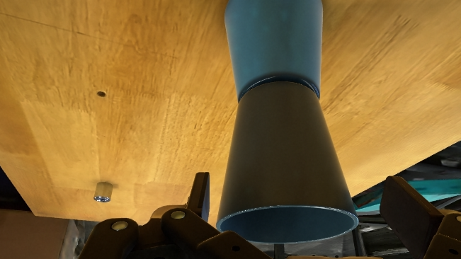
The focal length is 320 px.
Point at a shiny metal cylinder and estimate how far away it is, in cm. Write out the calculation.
Location: (105, 187)
Endpoints: (101, 202), (105, 182)
Apparent size = sqrt((105 - 101)^2 + (202 - 182)^2) = 20 px
Real size: about 3.7 cm
Distance from the camera = focal length * real size / apparent size = 320 * 3.7 / 20 = 59.2 cm
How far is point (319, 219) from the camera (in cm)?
20.4
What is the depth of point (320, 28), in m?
0.227
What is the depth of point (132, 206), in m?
0.668
